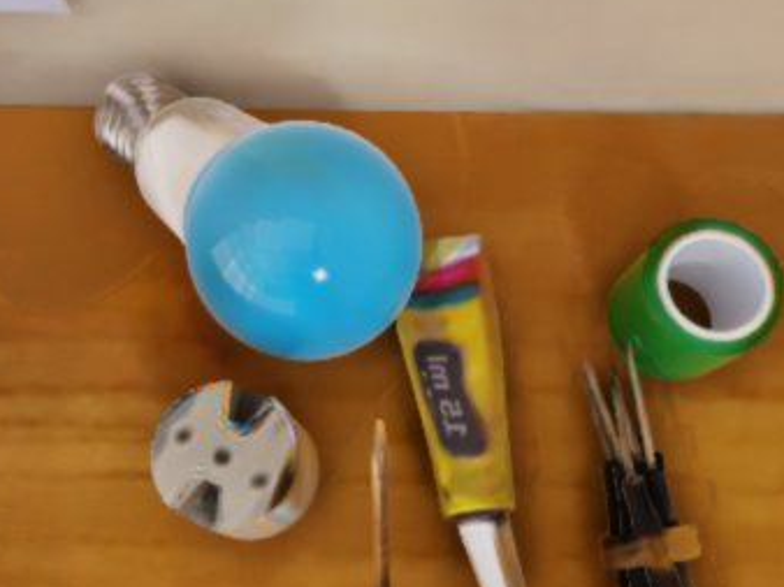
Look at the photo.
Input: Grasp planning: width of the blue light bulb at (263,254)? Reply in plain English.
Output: A gripper closing on the blue light bulb at (263,254) needs an opening of about 4.8 cm.
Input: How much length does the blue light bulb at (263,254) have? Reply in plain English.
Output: Measured end to end, the blue light bulb at (263,254) is approximately 7.6 cm.
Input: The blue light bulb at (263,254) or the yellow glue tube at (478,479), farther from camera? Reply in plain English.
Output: Ranking the blue light bulb at (263,254) and the yellow glue tube at (478,479) by depth, the farther comes out as the yellow glue tube.
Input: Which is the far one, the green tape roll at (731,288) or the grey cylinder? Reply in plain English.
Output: Seen from the camera, of the green tape roll at (731,288) and the grey cylinder the further one is the green tape roll.
